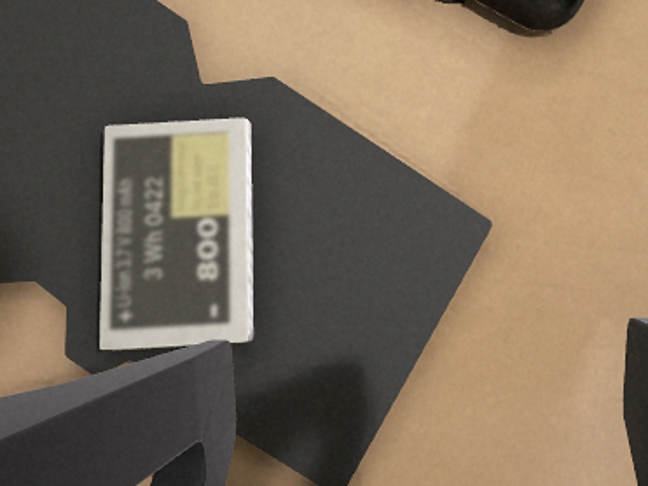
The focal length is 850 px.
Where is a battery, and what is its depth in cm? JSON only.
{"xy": [158, 201], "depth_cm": 19.3}
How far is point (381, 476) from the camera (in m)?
0.188
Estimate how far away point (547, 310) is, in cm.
19.5
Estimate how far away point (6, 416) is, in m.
0.064
